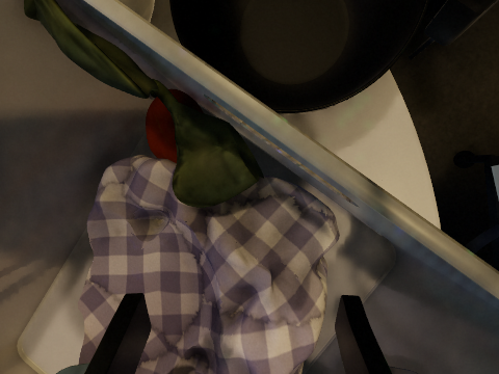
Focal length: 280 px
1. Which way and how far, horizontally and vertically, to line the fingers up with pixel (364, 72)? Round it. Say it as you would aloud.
right: four inches / up: three inches
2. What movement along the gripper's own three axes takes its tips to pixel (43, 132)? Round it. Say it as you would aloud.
left: five inches / up: two inches / forward: four inches
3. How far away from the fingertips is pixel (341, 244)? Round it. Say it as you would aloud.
six inches
